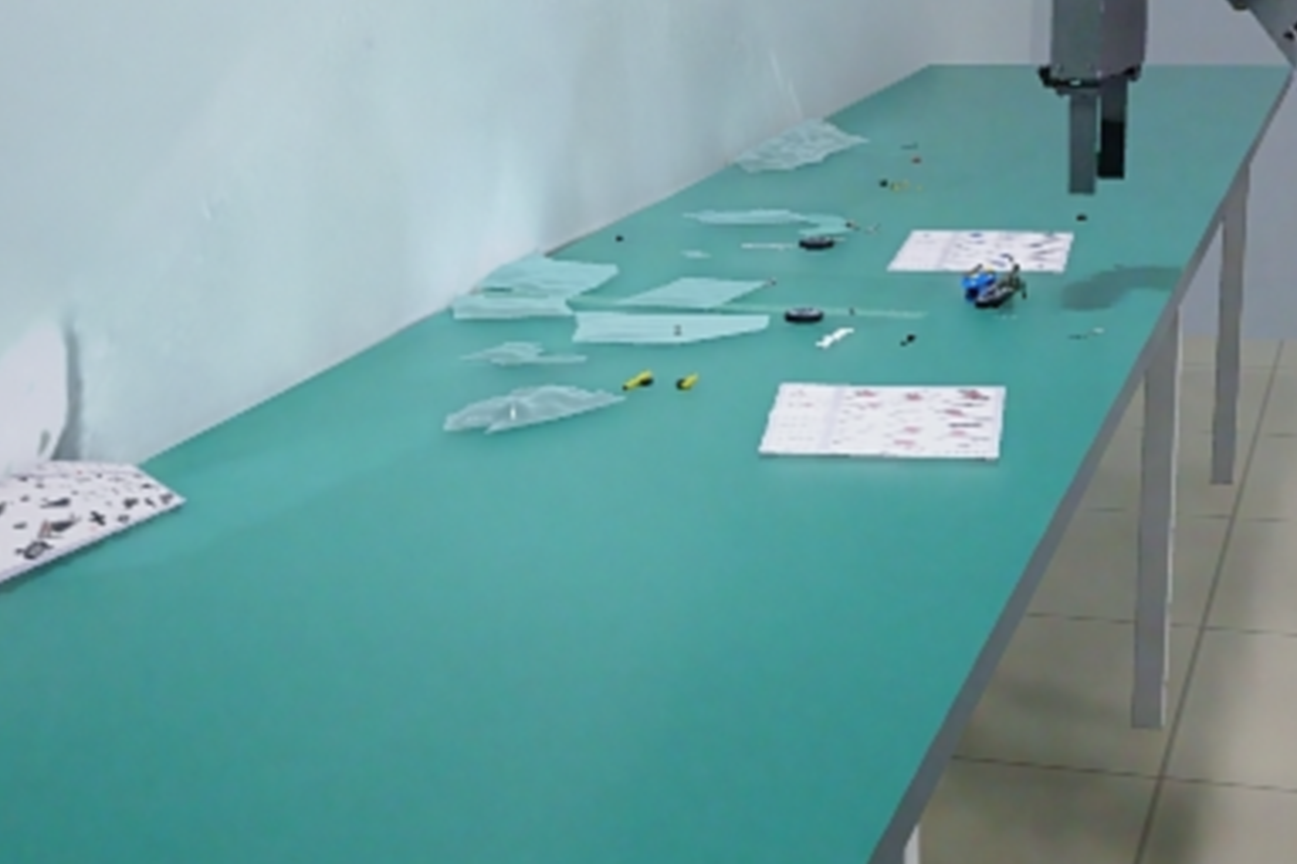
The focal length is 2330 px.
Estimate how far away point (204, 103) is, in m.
1.709
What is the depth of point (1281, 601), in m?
3.594
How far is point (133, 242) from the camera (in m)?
1.626
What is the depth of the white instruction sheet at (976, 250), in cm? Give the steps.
Real size ≈ 16.9 cm
Opposite edges: (900, 250), (1069, 250)
Apparent size = 1069 − 900 = 169 px
Depth = focal length × real size ÷ apparent size = 2330 × 16.9 ÷ 169 = 233.0 cm
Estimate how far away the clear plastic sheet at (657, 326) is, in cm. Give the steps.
Real size ≈ 16.2 cm
Opposite edges: (579, 326), (764, 326)
Apparent size = 764 − 579 = 185 px
Depth = focal length × real size ÷ apparent size = 2330 × 16.2 ÷ 185 = 204.0 cm
